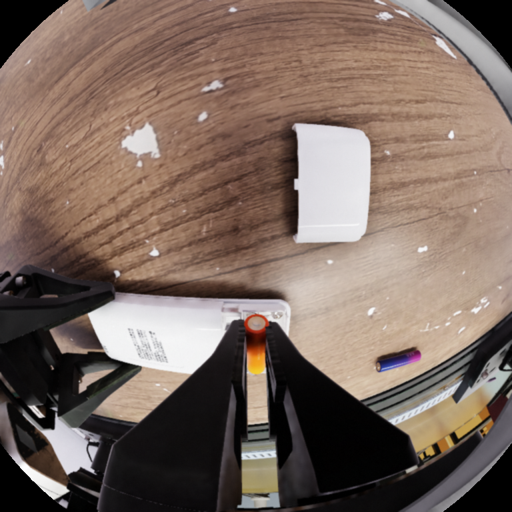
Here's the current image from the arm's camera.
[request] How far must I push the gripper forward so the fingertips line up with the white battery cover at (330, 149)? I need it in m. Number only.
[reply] 0.017
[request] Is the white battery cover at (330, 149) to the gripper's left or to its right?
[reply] right
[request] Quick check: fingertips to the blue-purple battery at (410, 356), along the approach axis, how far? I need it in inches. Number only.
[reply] 0.6
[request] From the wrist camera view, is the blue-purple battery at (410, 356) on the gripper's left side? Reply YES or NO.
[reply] NO.
